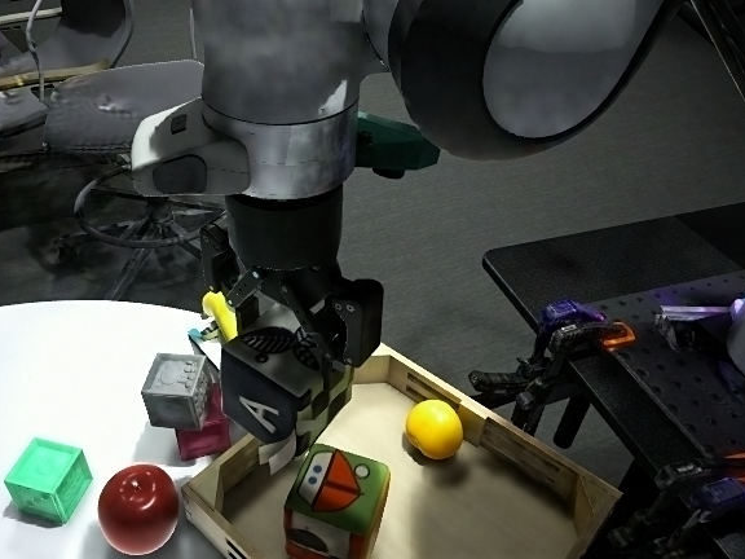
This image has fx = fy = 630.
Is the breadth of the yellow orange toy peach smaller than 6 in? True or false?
True.
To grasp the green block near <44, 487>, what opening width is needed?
Side to side, the width of the green block near <44, 487> is about 2.9 in.
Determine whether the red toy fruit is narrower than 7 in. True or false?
True.
